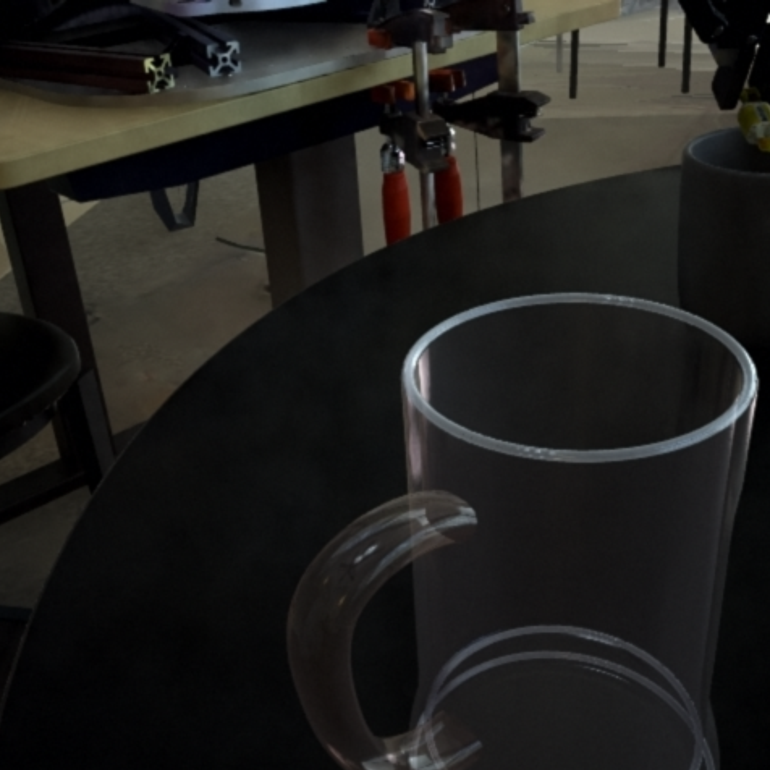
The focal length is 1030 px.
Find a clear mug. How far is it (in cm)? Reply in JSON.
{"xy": [609, 568], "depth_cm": 23.9}
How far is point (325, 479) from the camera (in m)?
0.490
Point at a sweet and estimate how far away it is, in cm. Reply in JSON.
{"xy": [756, 115], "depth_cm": 52.4}
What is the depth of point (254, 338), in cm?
63.0
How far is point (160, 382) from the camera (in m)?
2.214
